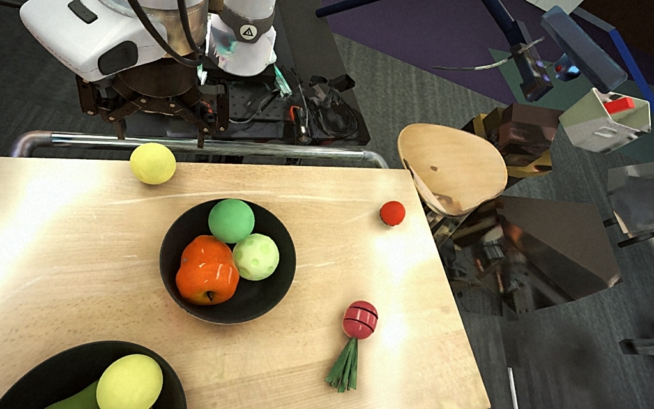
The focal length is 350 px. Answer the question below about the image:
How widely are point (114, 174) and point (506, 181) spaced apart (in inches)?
36.58

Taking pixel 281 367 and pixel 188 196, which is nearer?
pixel 281 367

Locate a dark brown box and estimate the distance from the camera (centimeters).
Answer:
(525, 130), 118.0 centimeters

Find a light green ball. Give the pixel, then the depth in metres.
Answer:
(250, 259), 0.459 metres

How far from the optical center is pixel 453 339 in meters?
0.593

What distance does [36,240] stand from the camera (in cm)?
43.5

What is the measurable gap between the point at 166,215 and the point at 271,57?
0.523m

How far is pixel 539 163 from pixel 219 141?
49.20 inches

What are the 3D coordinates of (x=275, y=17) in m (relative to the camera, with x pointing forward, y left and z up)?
(1.014, 0.150, 0.544)

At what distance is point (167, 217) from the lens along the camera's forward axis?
0.508 m

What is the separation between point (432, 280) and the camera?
2.076 feet

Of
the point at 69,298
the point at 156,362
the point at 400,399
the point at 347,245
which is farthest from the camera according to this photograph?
the point at 347,245

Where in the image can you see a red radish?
[363, 312]

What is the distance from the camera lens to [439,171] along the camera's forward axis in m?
0.883

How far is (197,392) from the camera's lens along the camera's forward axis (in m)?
0.425

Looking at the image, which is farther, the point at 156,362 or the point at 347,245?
the point at 347,245

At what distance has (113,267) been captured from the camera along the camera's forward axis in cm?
45.3

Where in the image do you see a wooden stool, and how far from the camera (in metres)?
(440, 180), 0.868 metres

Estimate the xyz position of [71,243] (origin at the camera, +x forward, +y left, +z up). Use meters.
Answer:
(0.448, 0.329, -0.050)

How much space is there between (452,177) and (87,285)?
787mm

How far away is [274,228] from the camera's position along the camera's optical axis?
51.1 cm

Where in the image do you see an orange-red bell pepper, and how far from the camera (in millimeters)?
[198,271], 417 millimeters

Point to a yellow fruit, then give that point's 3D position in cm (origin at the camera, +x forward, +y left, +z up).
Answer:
(147, 155), at (47.8, 24.6, 6.7)
